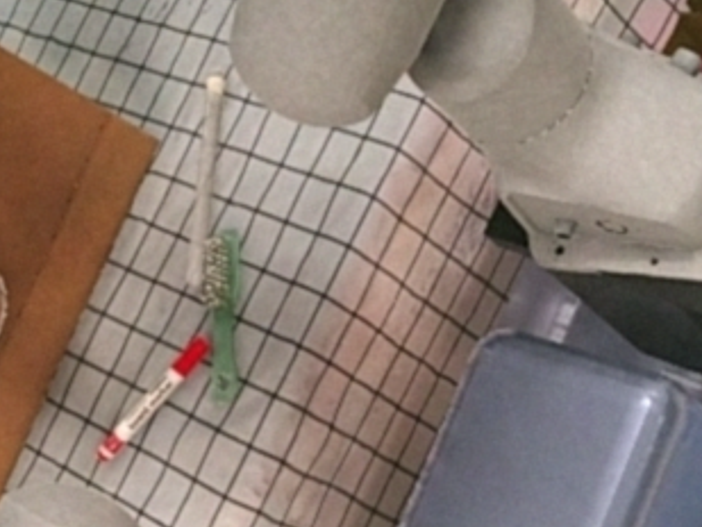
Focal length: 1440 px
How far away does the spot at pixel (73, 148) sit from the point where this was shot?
It's roughly 133.4 cm from the lens.
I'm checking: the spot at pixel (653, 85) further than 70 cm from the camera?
Yes
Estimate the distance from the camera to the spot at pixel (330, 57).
The spot at pixel (330, 57) sits about 79.8 cm away.
